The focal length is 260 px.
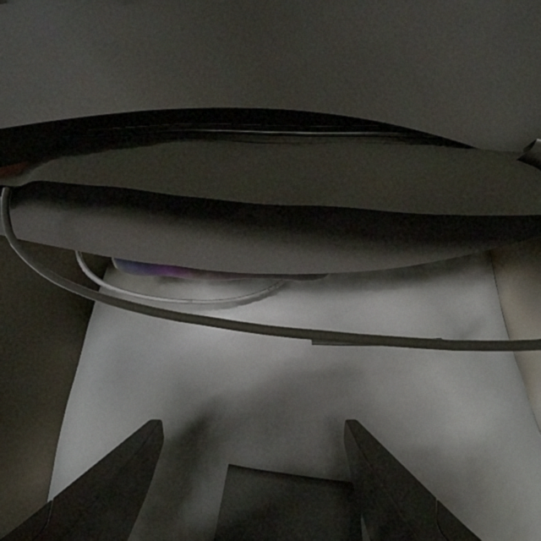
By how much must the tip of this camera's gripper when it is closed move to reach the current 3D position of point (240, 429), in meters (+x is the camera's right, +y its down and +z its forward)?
(-0.008, 0.017, 0.029)

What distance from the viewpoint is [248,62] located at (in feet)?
0.24

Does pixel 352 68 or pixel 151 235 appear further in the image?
pixel 151 235

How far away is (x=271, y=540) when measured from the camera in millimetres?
104

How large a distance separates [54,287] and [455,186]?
217 millimetres

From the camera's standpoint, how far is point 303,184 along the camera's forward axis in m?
0.08

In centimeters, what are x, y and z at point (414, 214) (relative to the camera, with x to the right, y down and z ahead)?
(6.5, -2.5, 11.7)

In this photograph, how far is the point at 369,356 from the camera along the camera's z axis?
0.14 m

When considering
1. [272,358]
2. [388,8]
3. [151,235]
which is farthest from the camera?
[272,358]

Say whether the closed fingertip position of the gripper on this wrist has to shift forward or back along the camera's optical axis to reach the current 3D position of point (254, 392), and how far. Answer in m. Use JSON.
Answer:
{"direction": "forward", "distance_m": 0.038}

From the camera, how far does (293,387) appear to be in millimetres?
137

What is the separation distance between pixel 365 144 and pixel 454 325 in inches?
5.21

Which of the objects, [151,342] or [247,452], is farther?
[151,342]

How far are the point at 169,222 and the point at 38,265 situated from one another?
5.3 centimetres

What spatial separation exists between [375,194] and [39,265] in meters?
0.11

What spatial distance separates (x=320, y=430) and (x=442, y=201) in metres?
0.11

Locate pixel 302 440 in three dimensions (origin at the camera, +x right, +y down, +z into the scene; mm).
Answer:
(15, 81, 124)

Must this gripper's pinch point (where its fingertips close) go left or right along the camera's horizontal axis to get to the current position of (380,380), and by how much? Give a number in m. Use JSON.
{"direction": "right", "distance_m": 0.065}

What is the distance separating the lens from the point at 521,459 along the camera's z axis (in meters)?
0.13

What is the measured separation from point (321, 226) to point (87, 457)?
0.17 meters

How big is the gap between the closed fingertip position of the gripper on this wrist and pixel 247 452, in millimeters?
35

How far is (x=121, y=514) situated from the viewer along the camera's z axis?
0.238 ft

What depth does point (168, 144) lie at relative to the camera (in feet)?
0.31

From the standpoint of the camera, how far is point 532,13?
0.06 meters

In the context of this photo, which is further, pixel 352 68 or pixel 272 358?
pixel 272 358

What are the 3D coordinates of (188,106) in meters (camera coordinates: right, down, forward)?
(-0.025, -0.051, 0.080)

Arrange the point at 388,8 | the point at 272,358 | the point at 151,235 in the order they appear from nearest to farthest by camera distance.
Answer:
the point at 388,8 → the point at 151,235 → the point at 272,358
